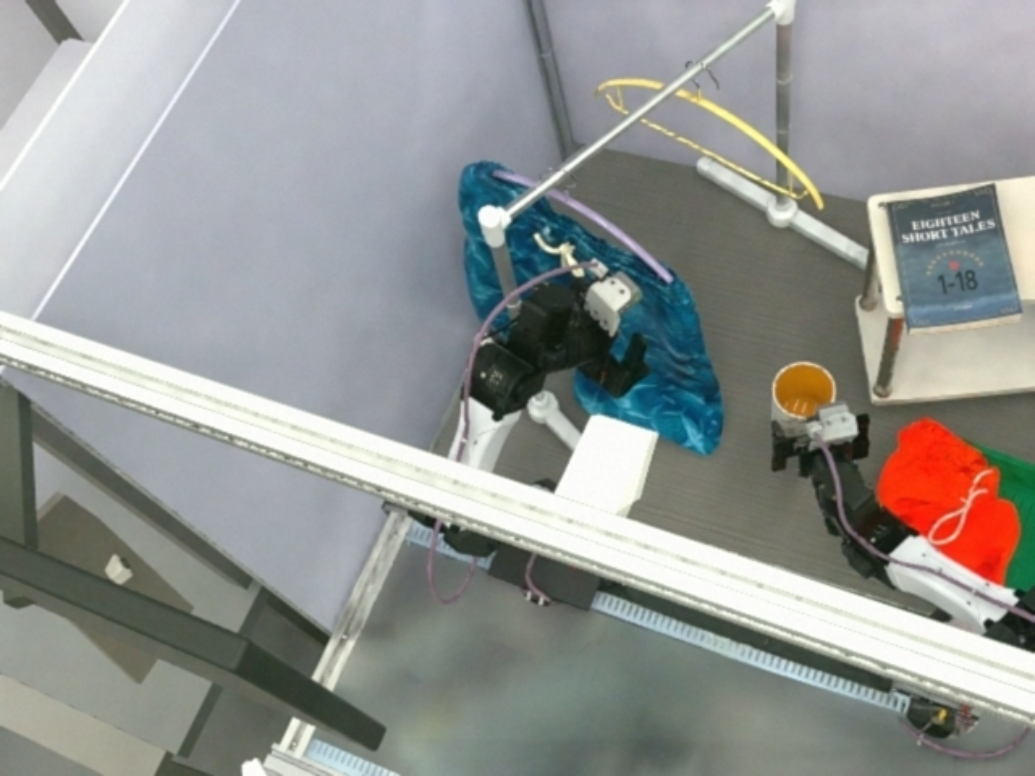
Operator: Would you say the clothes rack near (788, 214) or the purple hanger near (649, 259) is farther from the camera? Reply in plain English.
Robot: The clothes rack.
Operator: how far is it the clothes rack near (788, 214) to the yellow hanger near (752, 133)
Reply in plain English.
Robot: My estimate is 0.47 m.
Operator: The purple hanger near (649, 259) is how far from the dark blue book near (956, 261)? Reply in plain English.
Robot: I get 0.42 m.
